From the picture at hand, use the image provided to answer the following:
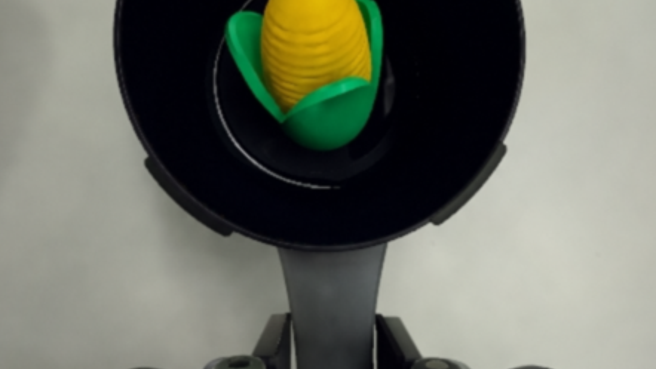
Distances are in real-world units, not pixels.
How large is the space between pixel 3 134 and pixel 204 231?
0.362 ft

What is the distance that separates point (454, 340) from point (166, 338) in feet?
0.441

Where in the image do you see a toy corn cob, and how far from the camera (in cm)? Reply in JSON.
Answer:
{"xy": [310, 9], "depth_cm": 10.8}

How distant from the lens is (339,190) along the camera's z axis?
0.182 metres

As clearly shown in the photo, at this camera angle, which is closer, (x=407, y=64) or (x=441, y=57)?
(x=441, y=57)

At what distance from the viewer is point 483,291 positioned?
0.190 metres

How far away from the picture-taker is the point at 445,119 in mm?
153

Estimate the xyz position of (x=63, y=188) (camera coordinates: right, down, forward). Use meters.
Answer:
(-0.128, 0.002, 0.191)

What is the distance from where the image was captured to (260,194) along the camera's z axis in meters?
0.158

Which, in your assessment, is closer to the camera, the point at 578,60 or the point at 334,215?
the point at 334,215

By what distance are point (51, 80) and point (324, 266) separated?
0.173 metres

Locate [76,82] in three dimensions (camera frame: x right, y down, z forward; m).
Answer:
(-0.125, -0.051, 0.192)

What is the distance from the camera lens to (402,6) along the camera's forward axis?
0.556 ft

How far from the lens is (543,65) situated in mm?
193

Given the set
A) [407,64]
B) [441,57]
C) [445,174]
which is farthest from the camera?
[407,64]

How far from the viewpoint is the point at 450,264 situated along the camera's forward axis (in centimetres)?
19.0

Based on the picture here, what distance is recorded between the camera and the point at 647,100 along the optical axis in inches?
7.58

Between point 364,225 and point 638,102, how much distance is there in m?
0.167
